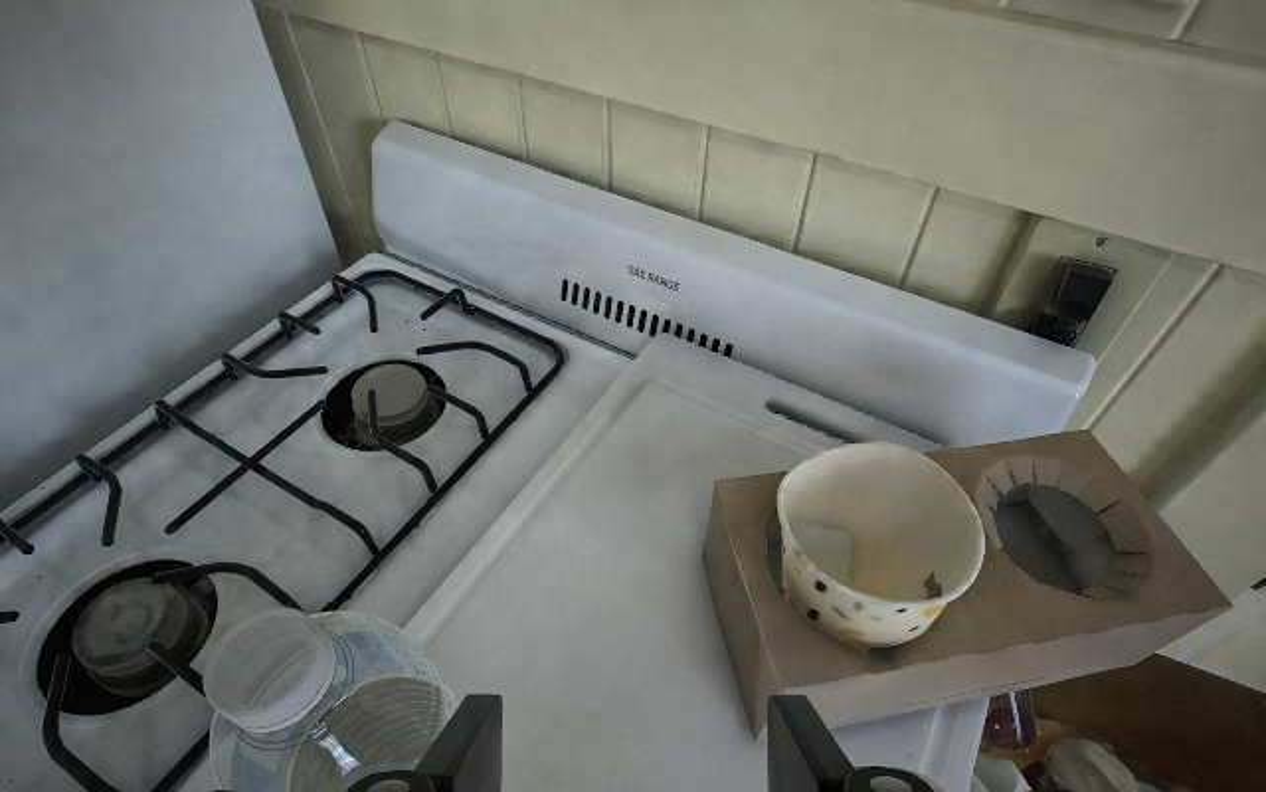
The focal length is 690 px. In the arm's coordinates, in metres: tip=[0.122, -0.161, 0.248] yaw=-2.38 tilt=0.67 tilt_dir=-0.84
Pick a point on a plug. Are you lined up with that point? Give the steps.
Plug: pixel (1081, 307)
Where the gripper would land, going straight down: below the picture
Error right in the picture ≈ 0.287 m
Error up in the picture ≈ 0.294 m
Picture right, in the arm's axes = (cos(yaw), sin(yaw)) = (cos(-2.38), sin(-2.38)) = (-0.724, -0.690)
Picture up, in the arm's axes = (-sin(yaw), cos(yaw)) = (0.690, -0.724)
Move = error right × picture right + error up × picture up = 0.287 × (-0.724, -0.690) + 0.294 × (0.690, -0.724) = (-0.005, -0.411) m
Goal = tip + move = (0.122, -0.161) + (-0.005, -0.411) = (0.117, -0.572) m
Distance to move = √((-0.005)² + (-0.411)²) = 0.411 m
Lined up (within 0.02 m)? 0.411 ≥ 0.02, so no
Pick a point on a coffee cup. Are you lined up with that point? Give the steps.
Coffee cup: pixel (916, 537)
Where the gripper would land, going straight down: below the picture
Error right in the picture ≈ 0.145 m
Error up in the picture ≈ 0.137 m
Picture right, in the arm's axes = (cos(yaw), sin(yaw)) = (cos(-2.38), sin(-2.38)) = (-0.724, -0.690)
Picture up, in the arm's axes = (-sin(yaw), cos(yaw)) = (0.690, -0.724)
Move = error right × picture right + error up × picture up = 0.145 × (-0.724, -0.690) + 0.137 × (0.690, -0.724) = (-0.010, -0.199) m
Goal = tip + move = (0.122, -0.161) + (-0.010, -0.199) = (0.112, -0.360) m
Distance to move = √((-0.010)² + (-0.199)²) = 0.199 m
Lined up (within 0.02 m)? 0.199 ≥ 0.02, so no
